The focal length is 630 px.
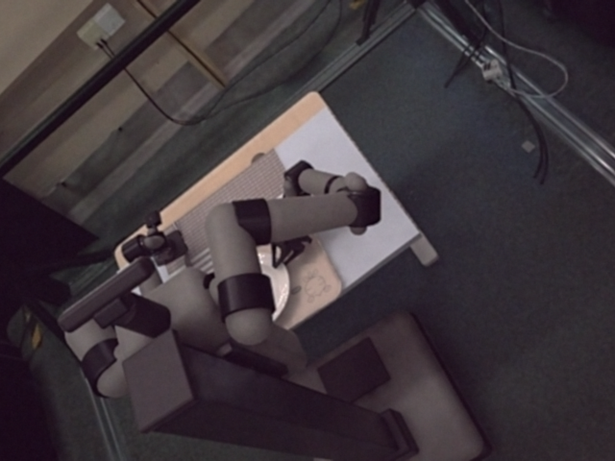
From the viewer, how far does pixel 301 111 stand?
1834 mm

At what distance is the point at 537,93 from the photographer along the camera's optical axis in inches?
86.58

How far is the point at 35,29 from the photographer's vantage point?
2.445 metres

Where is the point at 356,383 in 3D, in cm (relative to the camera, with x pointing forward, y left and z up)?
(191.5, -14.6, -46.2)

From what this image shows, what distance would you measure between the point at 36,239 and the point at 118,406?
2.767ft

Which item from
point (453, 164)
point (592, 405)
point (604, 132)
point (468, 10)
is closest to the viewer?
point (592, 405)

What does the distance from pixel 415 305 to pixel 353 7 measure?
1.385 m

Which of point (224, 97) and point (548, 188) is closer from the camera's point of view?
point (548, 188)

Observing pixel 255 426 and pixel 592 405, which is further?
pixel 592 405

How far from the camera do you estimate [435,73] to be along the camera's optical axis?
8.000 feet

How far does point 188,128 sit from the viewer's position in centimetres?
295.2

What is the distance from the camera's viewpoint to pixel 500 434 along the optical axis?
1.869 metres

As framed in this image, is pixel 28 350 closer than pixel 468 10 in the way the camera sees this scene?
No

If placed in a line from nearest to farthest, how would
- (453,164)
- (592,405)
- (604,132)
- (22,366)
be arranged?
(592,405) < (604,132) < (453,164) < (22,366)

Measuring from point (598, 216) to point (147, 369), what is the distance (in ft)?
5.028

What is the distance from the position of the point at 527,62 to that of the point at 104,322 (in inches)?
73.11

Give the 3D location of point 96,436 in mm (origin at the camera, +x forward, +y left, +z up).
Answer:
(2534, 849, -829)

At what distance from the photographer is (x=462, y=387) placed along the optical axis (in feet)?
6.448

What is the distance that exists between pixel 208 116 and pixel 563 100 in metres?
1.530

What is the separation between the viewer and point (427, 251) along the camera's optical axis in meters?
2.154

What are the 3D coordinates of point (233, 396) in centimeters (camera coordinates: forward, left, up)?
(105.4, 12.3, -27.6)

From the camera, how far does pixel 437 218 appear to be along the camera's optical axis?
221.2cm

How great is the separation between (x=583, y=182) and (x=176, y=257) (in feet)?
4.239
